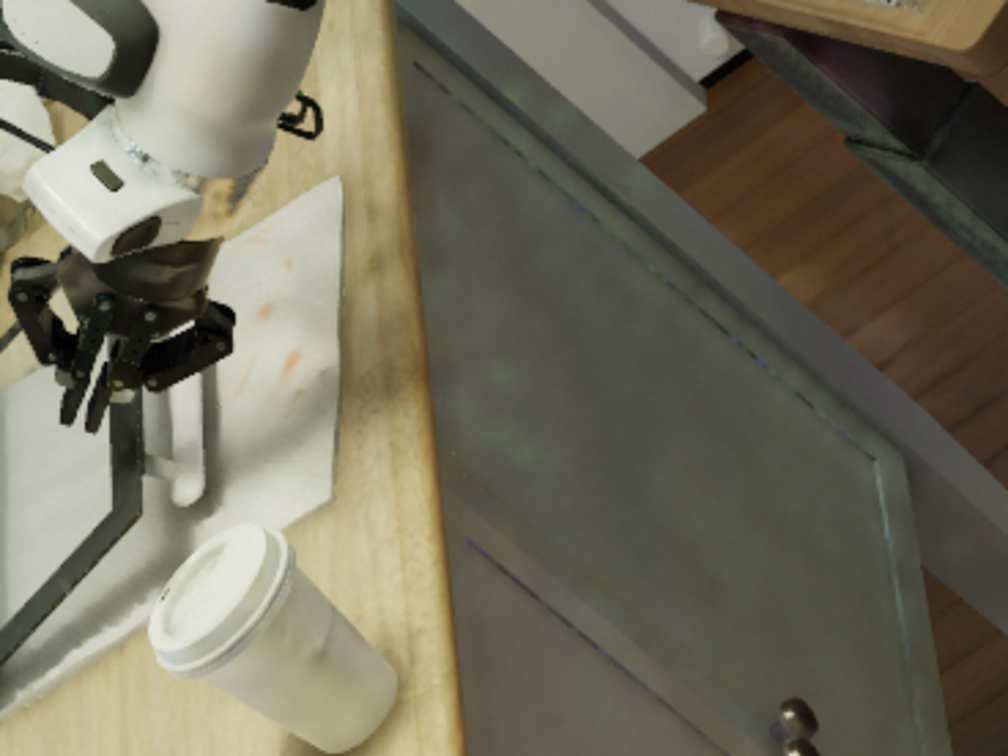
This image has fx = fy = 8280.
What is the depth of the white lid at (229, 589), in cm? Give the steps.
Actual size ~ 9.3 cm
Opposite edges: (159, 661), (284, 535)
Size in the image = sqrt((284 - 159)**2 + (661 - 535)**2) = 177 px
Depth = focal length * actual size / size in the image = 8280 * 9.3 / 177 = 435.1 cm
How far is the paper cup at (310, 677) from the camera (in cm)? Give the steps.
Actual size ~ 6.4 cm
Opposite edges: (274, 720), (353, 627)
Size in the image = sqrt((353 - 274)**2 + (720 - 627)**2) = 122 px
Depth = focal length * actual size / size in the image = 8280 * 6.4 / 122 = 434.4 cm
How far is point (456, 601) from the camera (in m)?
4.498
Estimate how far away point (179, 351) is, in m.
4.514
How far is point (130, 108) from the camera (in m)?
4.369
